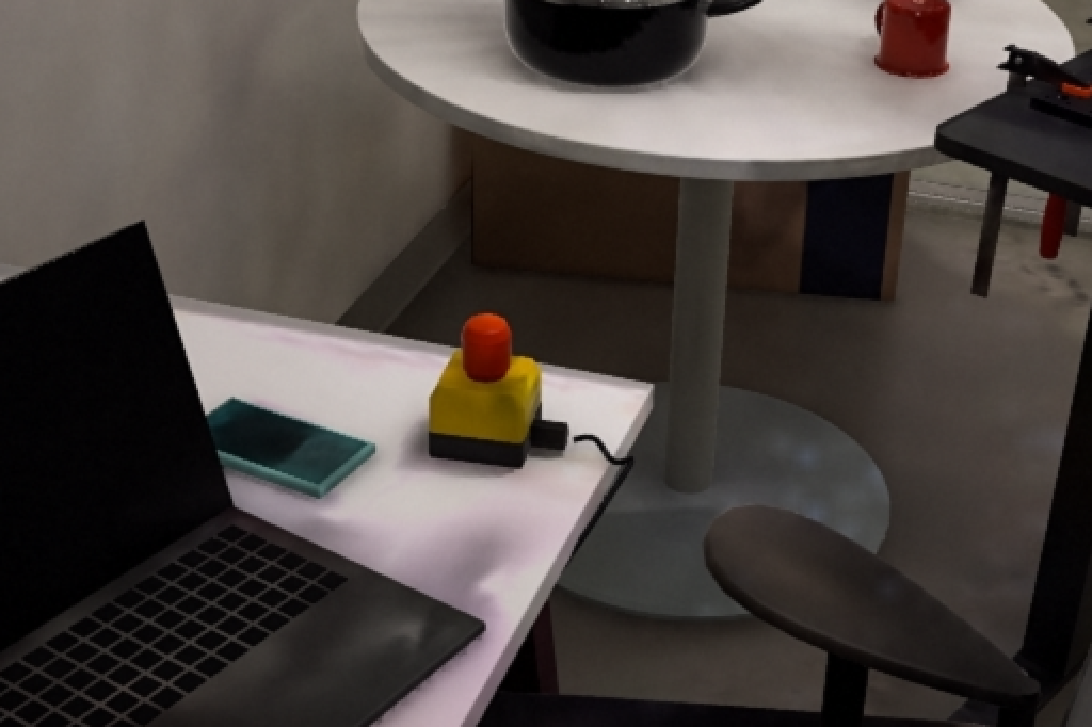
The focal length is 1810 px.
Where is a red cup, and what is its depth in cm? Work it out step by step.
Position in the image: (907, 22)
Endpoints: (879, 35), (948, 35)
Size in pixels = 948 - 879 = 69 px
Physical size ≈ 8.3 cm
Distance = focal length · physical size / size in pixels = 1810 · 8.3 / 69 = 217.7 cm
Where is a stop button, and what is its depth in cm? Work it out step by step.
Position in the image: (463, 425)
Endpoints: (493, 464), (509, 331)
Size in pixels = √((509 - 493)² + (464 - 331)²) = 134 px
Physical size ≈ 10.4 cm
Distance = focal length · physical size / size in pixels = 1810 · 10.4 / 134 = 140.5 cm
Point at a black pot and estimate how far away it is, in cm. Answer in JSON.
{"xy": [587, 41], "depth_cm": 203.2}
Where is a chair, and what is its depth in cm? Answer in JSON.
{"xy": [890, 623], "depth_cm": 137.4}
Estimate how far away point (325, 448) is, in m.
1.384
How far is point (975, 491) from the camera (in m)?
2.744
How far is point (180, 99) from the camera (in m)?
2.271
